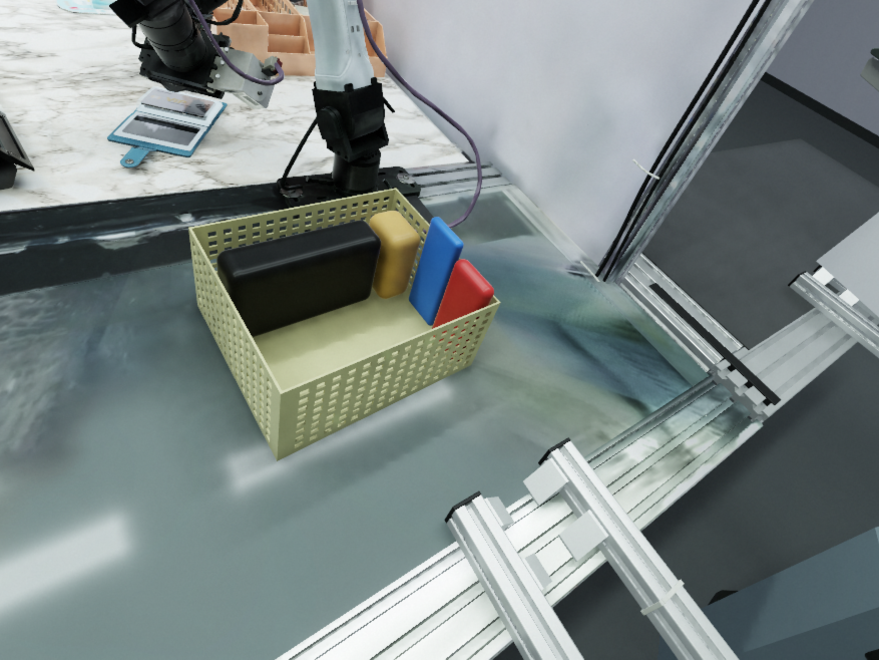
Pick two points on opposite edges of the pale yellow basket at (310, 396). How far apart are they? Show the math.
True size ~ 22.8 cm
Edges: (300, 206), (397, 401)
Apparent size = sqrt((397 - 300)**2 + (401 - 206)**2) = 218 px
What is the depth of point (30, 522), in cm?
36.4
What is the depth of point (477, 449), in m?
0.506
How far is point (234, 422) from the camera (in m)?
0.457
